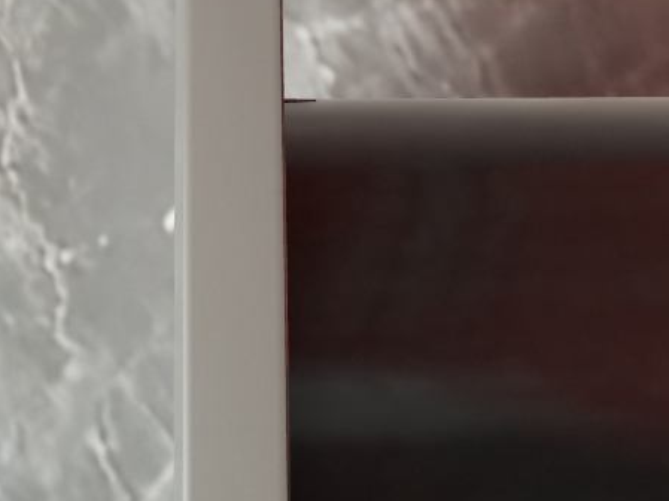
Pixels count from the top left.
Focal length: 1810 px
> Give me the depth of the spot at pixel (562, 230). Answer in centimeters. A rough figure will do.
Maybe 12 centimeters.
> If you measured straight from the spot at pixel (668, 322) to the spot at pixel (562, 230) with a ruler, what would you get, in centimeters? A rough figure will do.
Close to 1 centimeter.
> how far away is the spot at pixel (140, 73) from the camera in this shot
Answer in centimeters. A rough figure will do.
27 centimeters.
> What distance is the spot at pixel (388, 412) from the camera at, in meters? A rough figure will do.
Around 0.11 meters.
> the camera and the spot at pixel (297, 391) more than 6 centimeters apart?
yes
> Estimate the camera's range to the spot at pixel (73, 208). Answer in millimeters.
268 millimeters from the camera.
